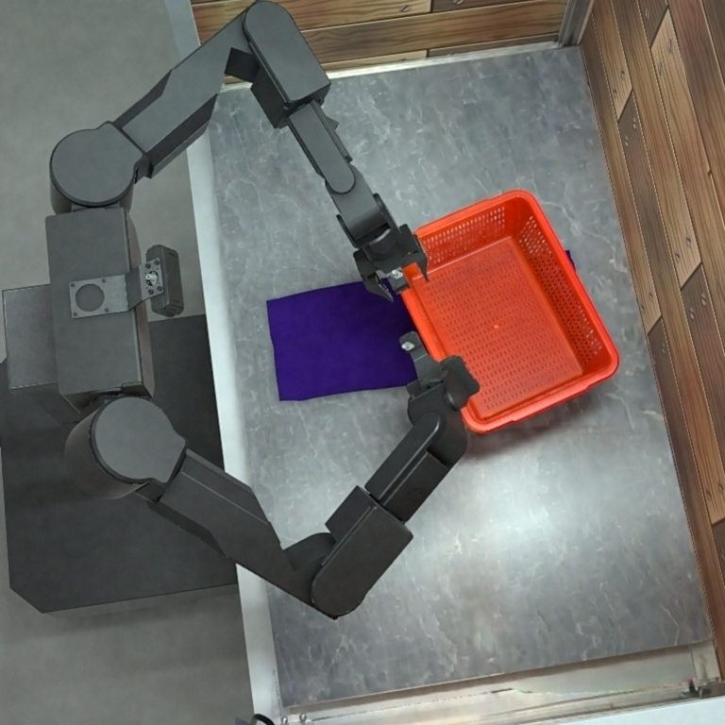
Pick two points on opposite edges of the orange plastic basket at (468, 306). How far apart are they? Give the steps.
Physical size ≈ 36.5 cm
Opposite edges: (453, 212), (551, 407)
Size in pixels = √((551 - 453)² + (407 - 212)²) = 218 px
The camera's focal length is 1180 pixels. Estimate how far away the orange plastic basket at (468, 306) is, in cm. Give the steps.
Distance = focal length · physical size / size in pixels = 1180 · 36.5 / 218 = 197.6 cm
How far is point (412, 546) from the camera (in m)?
2.01
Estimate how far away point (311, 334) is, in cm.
210.5
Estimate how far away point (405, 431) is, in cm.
206.2
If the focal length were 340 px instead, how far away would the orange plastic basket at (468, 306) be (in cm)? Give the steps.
Distance = focal length · physical size / size in pixels = 340 · 36.5 / 218 = 56.9 cm
